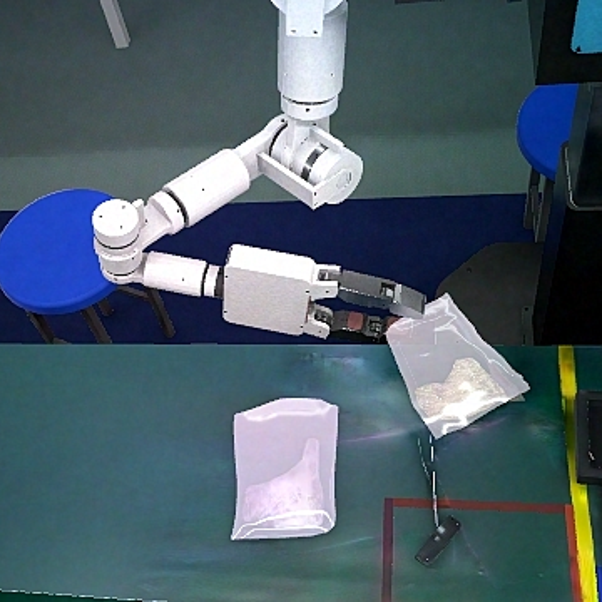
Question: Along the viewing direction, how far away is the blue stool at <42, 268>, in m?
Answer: 1.96

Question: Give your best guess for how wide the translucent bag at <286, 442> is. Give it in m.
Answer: 0.14

